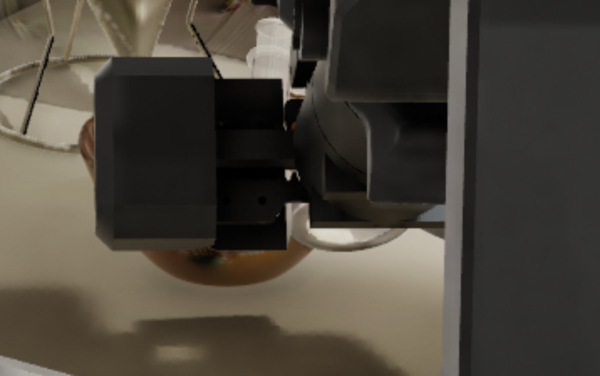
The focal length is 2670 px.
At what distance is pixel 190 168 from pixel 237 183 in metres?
0.021

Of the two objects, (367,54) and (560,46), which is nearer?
(560,46)

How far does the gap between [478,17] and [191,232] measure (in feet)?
1.335

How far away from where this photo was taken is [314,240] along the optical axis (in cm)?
98.1

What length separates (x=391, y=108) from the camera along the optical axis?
0.758 metres

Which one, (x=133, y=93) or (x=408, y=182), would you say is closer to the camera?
(x=408, y=182)

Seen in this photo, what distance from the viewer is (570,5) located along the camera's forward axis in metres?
0.471

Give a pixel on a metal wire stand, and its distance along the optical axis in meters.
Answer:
(94, 57), 1.309 meters

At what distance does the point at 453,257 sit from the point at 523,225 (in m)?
0.021

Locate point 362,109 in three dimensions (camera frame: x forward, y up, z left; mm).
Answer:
(763, 22, -18)

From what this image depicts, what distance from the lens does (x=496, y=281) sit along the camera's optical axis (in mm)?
477

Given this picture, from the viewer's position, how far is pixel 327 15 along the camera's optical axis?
0.711 meters

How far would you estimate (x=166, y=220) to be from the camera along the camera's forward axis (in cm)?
86.7

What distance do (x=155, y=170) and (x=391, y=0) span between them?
201 millimetres

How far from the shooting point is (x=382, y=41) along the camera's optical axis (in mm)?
697

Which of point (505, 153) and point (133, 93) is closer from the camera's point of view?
point (505, 153)

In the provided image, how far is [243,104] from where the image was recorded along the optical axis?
90.6 cm

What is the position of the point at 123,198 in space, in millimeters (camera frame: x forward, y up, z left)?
(863, -4, 57)
